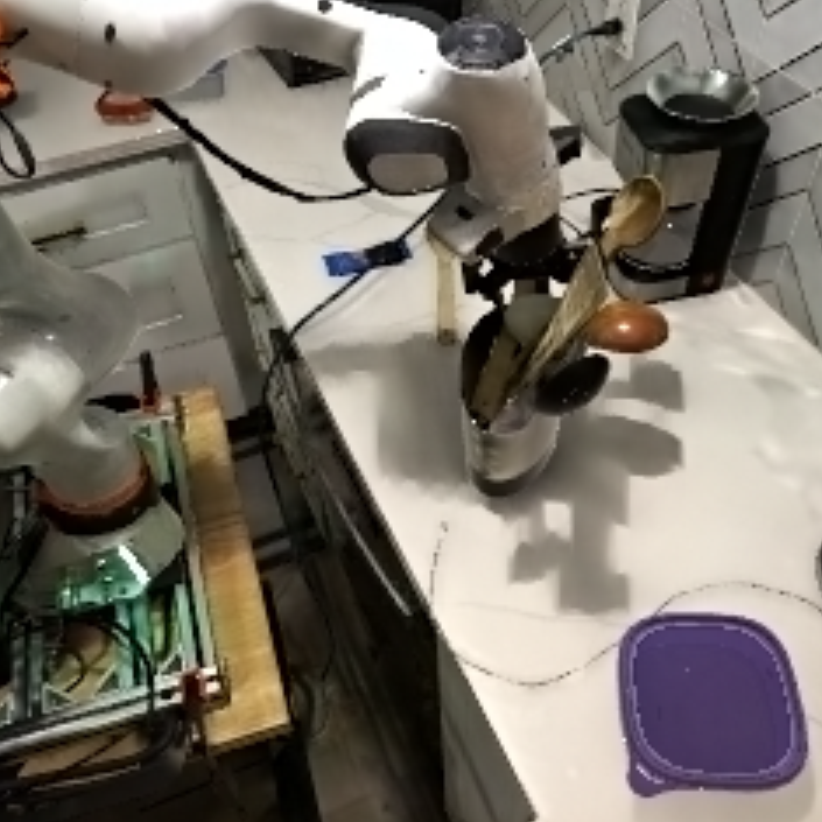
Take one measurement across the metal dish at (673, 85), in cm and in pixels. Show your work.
Actual size ≈ 12.9 cm
Edge pixels: (651, 97), (758, 97)
Apparent size = 758 − 651 = 107 px
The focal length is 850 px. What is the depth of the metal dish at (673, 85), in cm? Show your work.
Distance from the camera = focal length × actual size ÷ apparent size = 850 × 12.9 ÷ 107 = 102.5 cm
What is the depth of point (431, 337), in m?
1.187
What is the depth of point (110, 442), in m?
0.965
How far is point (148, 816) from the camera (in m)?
1.651
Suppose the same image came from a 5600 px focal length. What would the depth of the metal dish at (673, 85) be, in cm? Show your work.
Distance from the camera = focal length × actual size ÷ apparent size = 5600 × 12.9 ÷ 107 = 675.1 cm
